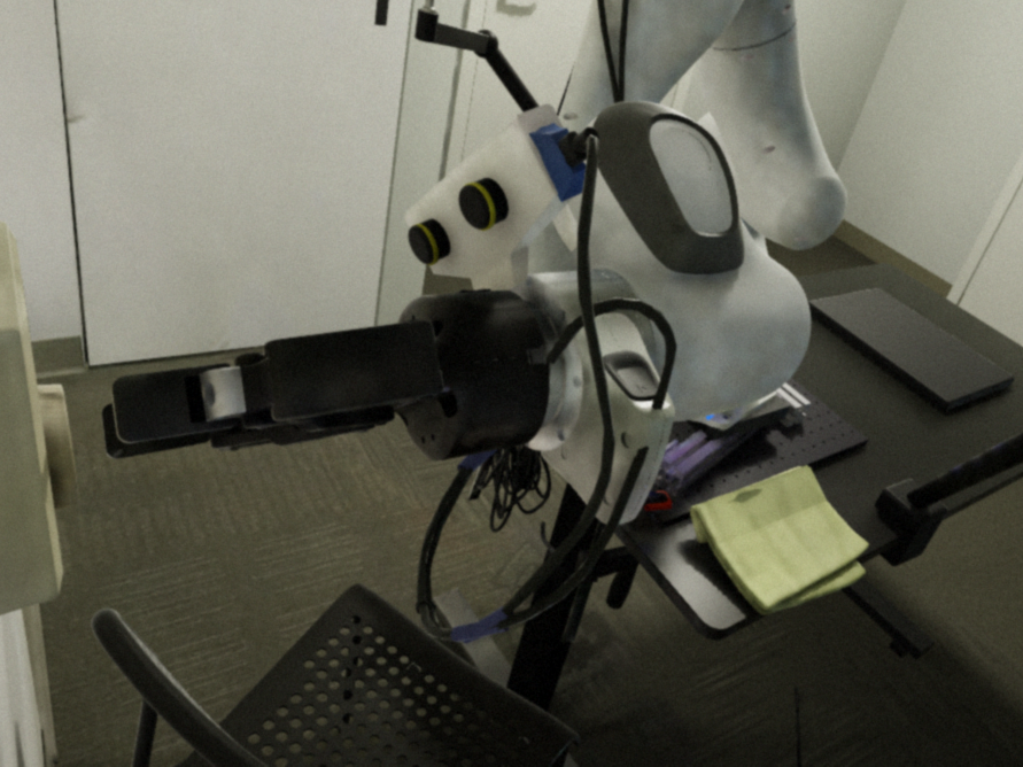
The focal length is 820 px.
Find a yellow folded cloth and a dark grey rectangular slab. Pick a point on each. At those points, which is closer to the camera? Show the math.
Yellow folded cloth: at (806, 555), depth ≈ 102.0 cm
Dark grey rectangular slab: at (903, 331), depth ≈ 163.7 cm
Compare the depths: 102.0 < 163.7
Closer to the camera: yellow folded cloth
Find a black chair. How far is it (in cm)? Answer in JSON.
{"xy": [160, 698], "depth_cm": 65.7}
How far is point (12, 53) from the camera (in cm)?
165.8
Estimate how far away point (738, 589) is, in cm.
96.5
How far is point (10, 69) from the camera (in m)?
1.672
